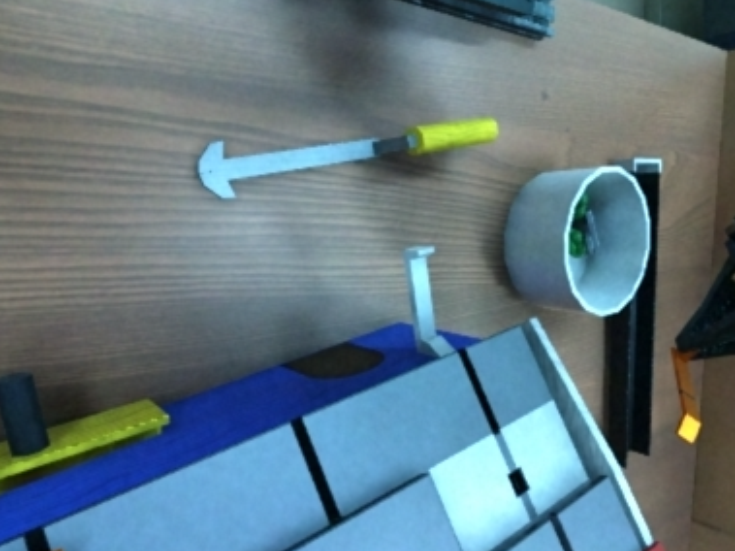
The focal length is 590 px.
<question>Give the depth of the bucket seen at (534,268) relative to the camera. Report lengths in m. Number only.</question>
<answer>0.55</answer>
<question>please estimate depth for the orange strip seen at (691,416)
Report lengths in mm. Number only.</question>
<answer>380</answer>
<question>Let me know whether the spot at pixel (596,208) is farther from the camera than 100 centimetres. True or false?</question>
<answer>false</answer>
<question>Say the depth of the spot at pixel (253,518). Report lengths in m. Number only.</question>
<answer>0.26</answer>
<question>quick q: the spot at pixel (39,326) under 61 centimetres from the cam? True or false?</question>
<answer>true</answer>
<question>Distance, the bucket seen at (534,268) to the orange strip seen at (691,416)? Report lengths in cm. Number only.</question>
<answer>20</answer>
